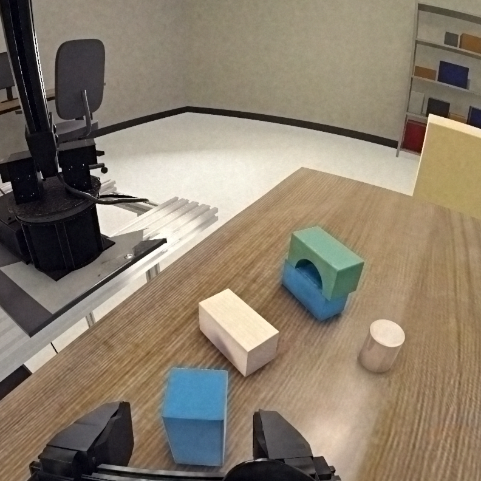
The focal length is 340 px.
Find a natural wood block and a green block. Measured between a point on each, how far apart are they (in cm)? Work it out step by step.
Natural wood block: at (230, 325), depth: about 23.5 cm
Green block: at (339, 274), depth: about 24.1 cm
Gap in the image plane: about 8.9 cm
Depth gap = 24.1 - 23.5 = 0.6 cm
Straight-line distance = sqrt(gap in the image plane^2 + depth gap^2) = sqrt(8.9^2 + 0.6^2) = 8.9 cm
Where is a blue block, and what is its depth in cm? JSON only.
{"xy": [184, 421], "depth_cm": 14.3}
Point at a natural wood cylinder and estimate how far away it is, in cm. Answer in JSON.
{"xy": [376, 344], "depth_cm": 22.0}
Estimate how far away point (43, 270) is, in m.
0.327
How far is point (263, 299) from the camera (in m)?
0.303
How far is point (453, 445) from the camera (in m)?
0.172
